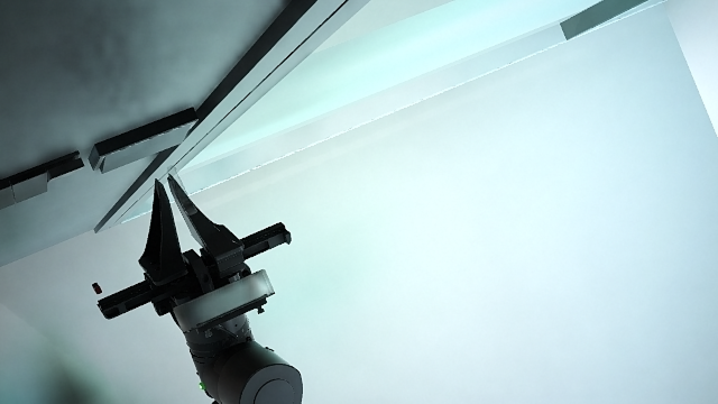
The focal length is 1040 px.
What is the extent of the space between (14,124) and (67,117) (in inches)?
2.24

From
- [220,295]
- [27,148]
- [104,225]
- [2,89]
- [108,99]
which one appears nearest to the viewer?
[2,89]

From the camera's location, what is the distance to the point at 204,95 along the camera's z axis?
81.2 centimetres

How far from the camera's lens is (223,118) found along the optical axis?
3.072 feet

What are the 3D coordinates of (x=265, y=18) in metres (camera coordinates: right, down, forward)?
(-0.053, -0.104, 0.590)

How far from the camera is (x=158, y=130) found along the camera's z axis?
0.837m

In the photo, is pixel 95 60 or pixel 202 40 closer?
pixel 95 60

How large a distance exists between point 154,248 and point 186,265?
36 mm

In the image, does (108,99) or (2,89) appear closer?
(2,89)

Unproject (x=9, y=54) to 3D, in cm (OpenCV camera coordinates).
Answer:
(-14.3, -6.1, 42.6)

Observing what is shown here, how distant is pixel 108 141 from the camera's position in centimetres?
82.4

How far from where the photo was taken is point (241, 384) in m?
0.848

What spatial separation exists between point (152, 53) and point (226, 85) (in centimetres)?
21.5

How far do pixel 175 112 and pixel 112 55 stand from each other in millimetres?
326

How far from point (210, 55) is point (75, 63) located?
5.83 inches

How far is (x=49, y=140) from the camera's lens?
706mm

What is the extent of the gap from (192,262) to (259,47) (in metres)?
0.277

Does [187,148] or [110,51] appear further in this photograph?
[187,148]

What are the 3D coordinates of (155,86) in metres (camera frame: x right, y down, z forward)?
(-0.131, -0.074, 0.667)

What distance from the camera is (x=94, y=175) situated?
1071mm

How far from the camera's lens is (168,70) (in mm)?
625

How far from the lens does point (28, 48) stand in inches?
16.94

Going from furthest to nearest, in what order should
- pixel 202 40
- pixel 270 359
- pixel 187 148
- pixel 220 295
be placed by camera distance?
pixel 187 148, pixel 270 359, pixel 220 295, pixel 202 40
